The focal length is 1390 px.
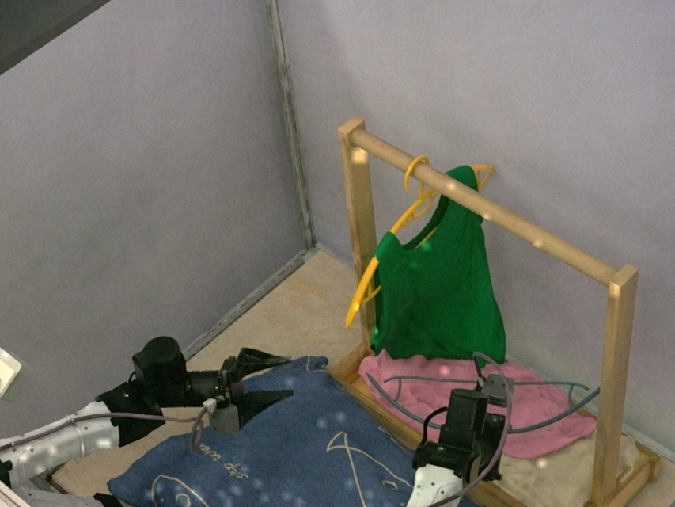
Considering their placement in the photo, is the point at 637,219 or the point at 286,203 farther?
the point at 286,203

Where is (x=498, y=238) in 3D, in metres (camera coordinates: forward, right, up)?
(2.446, 0.283, 0.027)

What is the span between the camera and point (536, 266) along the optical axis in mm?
2416

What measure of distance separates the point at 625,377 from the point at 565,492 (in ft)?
0.939

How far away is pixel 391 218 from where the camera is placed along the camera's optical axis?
104.56 inches

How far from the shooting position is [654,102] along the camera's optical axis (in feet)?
6.486

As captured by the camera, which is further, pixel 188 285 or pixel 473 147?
pixel 188 285

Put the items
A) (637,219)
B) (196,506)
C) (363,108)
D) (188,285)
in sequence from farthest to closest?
(188,285) > (363,108) > (196,506) > (637,219)

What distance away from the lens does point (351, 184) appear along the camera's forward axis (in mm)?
2267

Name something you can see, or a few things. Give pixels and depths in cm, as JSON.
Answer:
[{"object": "green cloth", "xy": [436, 284], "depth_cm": 235.1}, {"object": "teal plastic clothes hanger", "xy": [558, 418], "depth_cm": 222.5}, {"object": "yellow hanger", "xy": [358, 297], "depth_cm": 215.6}, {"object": "wooden clothes rack", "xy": [612, 398], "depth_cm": 208.7}]

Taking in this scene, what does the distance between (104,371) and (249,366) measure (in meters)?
0.571

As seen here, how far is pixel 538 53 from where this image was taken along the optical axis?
2.088m

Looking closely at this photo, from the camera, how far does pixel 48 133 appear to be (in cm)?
222.8

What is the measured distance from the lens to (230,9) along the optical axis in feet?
7.962

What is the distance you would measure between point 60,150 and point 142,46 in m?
0.220

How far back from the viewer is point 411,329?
246.0 cm

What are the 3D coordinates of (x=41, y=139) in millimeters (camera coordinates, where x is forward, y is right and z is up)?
(2221, -471, 182)

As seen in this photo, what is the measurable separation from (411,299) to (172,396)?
0.451m
